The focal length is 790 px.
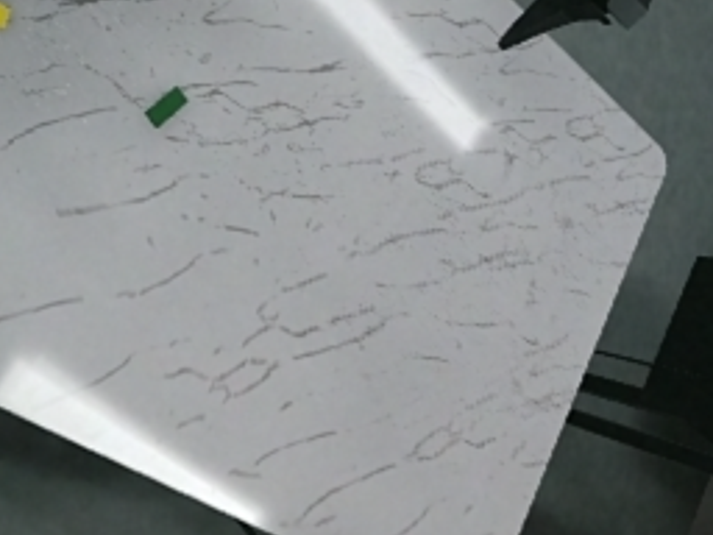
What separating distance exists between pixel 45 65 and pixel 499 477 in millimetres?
756

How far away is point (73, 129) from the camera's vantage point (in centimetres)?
70.7

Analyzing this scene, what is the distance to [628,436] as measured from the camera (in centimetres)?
146.5

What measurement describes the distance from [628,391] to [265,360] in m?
1.31

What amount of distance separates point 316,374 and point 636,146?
587 millimetres

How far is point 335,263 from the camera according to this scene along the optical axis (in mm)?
896

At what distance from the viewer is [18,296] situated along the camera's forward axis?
0.70 metres

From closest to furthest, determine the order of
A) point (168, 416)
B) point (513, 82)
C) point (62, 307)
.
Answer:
point (62, 307) < point (168, 416) < point (513, 82)

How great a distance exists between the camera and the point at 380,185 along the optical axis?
91.9cm

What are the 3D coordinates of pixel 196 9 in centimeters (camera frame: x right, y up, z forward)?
(-16.0, 25.9, 76.4)

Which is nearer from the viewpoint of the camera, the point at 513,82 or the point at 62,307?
the point at 62,307

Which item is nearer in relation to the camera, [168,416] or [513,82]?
[168,416]

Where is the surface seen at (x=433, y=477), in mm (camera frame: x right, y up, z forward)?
(88, -253, 1012)

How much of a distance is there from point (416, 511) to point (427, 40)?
1.848 ft

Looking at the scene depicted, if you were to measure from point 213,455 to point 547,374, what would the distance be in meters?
0.49

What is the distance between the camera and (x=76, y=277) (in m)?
0.73

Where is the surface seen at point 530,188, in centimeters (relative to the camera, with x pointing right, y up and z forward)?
(22.0, 10.5, 105.6)

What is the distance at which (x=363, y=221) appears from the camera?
0.91 m

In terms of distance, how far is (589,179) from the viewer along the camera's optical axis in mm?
1117

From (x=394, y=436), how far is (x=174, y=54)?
512 millimetres

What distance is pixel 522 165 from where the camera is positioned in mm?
1044

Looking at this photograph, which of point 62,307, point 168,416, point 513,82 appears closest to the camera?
point 62,307
